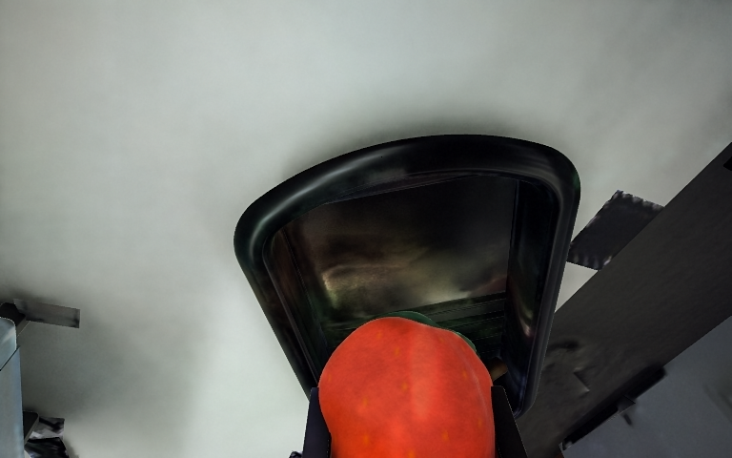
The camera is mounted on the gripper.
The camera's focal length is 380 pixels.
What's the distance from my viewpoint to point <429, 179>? 15.5 centimeters from the camera.
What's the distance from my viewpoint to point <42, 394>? 26.4 centimeters from the camera.
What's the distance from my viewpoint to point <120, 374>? 25.7 centimeters from the camera.
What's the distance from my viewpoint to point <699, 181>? 115.6 centimeters from the camera.
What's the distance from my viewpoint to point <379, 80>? 15.4 centimeters from the camera.
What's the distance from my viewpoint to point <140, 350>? 24.4 centimeters from the camera.
